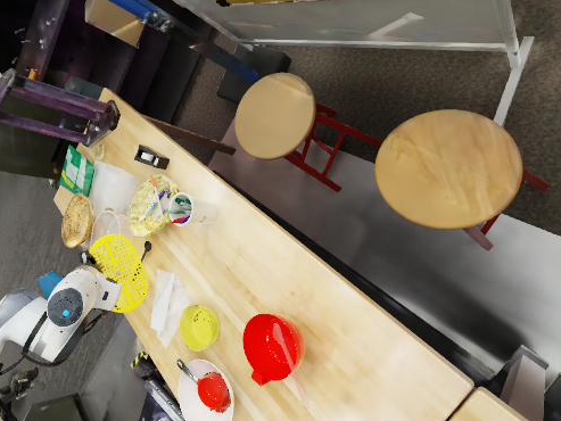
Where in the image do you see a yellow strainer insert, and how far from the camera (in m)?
(102, 241), 1.013 m

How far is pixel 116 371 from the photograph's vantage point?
2.585 m

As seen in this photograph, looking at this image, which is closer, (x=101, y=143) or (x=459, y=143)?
(x=459, y=143)

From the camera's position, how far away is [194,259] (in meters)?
1.130

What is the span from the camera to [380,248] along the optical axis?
1839 mm

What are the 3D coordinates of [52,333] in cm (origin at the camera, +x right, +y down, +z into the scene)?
(-45.0, 24.4, 67.6)

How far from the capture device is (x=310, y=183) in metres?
2.010

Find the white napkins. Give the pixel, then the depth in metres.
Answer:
(175, 304), 1.138 metres

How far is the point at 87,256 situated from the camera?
90.5 centimetres

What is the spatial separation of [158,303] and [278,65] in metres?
1.430

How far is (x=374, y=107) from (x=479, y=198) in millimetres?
907

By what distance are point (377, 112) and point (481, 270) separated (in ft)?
2.473

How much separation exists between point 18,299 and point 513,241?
5.321 ft

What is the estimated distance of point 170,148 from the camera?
122.2cm

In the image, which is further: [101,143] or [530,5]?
[530,5]

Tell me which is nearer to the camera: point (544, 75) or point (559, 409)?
point (559, 409)

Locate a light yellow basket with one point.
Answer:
[167,219]

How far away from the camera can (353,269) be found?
188.6 cm

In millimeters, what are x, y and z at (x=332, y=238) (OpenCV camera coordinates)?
(198, 114, 1938)

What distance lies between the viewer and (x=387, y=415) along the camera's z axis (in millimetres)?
866
